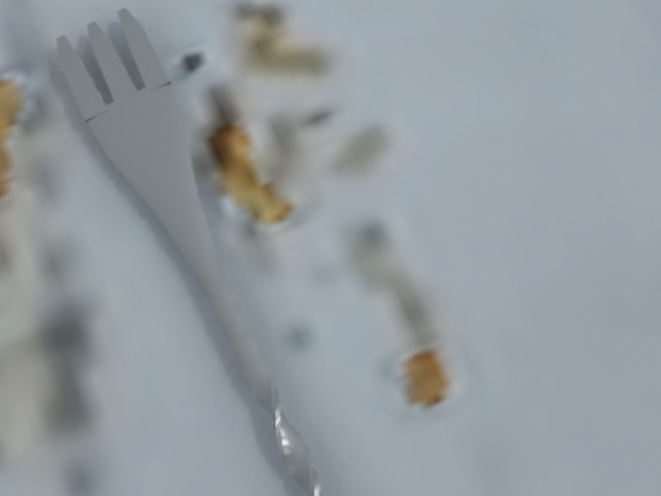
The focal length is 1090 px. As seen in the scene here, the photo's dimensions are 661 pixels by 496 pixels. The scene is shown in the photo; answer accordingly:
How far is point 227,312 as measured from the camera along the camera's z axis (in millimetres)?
172

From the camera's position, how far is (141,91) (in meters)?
0.19

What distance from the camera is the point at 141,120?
184mm

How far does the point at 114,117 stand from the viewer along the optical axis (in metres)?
0.18

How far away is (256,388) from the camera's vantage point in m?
0.17

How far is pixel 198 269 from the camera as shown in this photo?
0.572 feet

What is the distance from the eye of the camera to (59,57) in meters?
0.19
